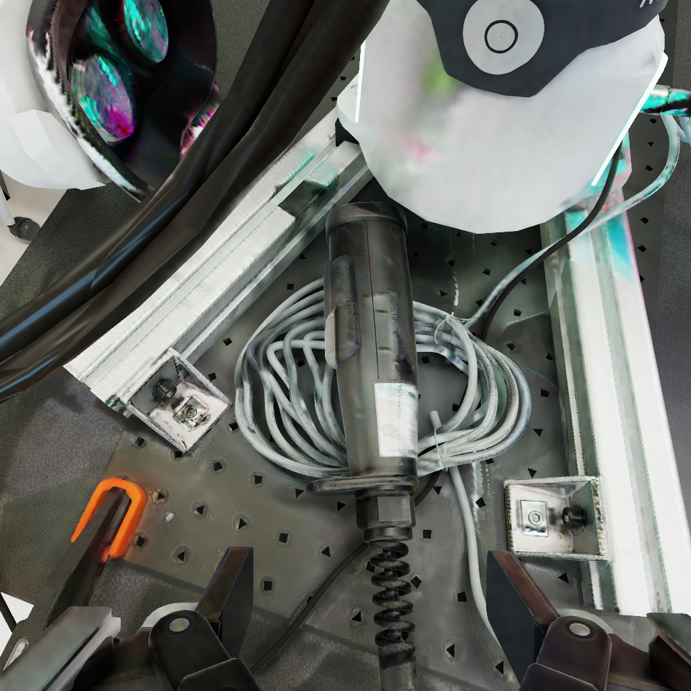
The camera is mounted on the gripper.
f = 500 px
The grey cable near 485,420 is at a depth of 0.270m.
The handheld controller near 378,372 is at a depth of 0.259m.
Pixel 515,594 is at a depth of 0.127m.
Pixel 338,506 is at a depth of 0.286m.
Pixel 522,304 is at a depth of 0.332m.
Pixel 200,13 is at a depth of 0.337m.
